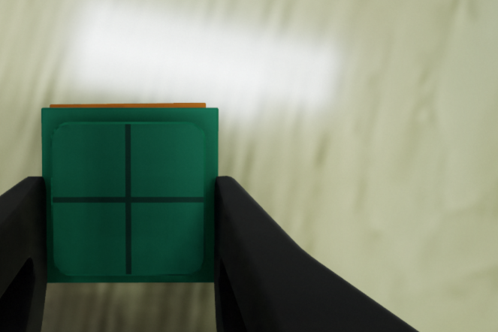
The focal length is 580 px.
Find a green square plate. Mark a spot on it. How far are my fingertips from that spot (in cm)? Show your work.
Where the fingertips would meet: pixel (131, 203), depth ≈ 10.6 cm
Green square plate: pixel (122, 188), depth ≈ 9.9 cm
Ahead = object depth - fingertip depth = 9.9 - 10.6 = -0.7 cm
Right of the fingertips ≈ -0.1 cm
Down from the fingertips ≈ -0.3 cm
Distance = √(ahead² + right² + down²) = √((-0.7)² + (-0.1)² + (-0.3)²) = 0.8 cm
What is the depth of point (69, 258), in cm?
9.9
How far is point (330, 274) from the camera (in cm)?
6.3
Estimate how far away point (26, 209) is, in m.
0.089
